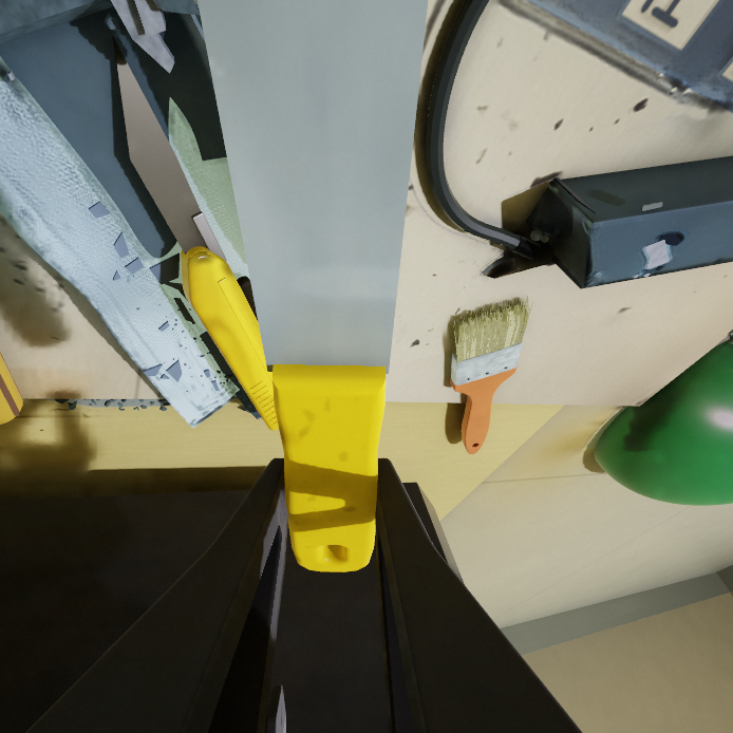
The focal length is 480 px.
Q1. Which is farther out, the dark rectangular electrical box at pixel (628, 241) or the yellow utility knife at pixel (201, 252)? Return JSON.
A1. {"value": "dark rectangular electrical box"}

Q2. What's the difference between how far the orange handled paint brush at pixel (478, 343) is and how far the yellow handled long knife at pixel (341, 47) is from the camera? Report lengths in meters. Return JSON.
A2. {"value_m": 0.312}

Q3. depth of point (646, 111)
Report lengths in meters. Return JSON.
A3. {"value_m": 0.254}

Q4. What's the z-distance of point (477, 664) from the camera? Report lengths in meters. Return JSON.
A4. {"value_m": 0.061}

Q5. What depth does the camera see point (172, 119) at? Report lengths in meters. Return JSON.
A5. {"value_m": 0.188}

